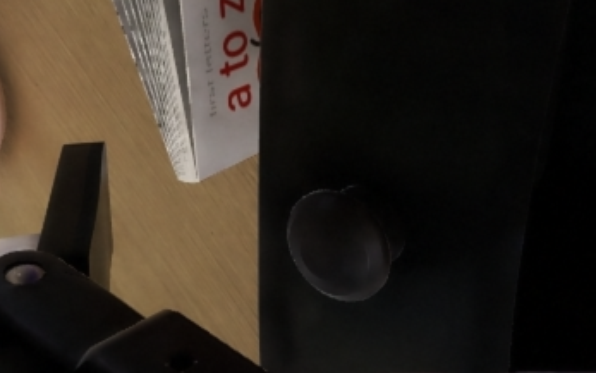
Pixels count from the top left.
1. Is pixel column 196, row 286 less than 700 millimeters out from the lens?
A. No
B. Yes
B.
2. In three-dimensional space, how far apart are pixel column 401, row 7 and pixel column 114, row 263?
A. 439 millimeters
B. 4546 millimeters
C. 957 millimeters
D. 2086 millimeters
A.
3. For pixel column 370, row 69 and pixel column 127, row 176, whose distance to the camera is larger?
A. pixel column 127, row 176
B. pixel column 370, row 69
A.
4. In this picture, how far from the camera is pixel column 38, row 306?
A. 105 millimeters
B. 174 millimeters
A.
5. Pixel column 547, row 330 further away than pixel column 401, row 7?
A. No
B. Yes
B.
6. Please report the distance between the lens and pixel column 114, row 263.
A. 296 millimeters
B. 593 millimeters
B.
7. What is the distance between pixel column 196, row 286 and pixel column 38, row 306, measured point to point?
A. 892 millimeters
B. 443 millimeters
B.
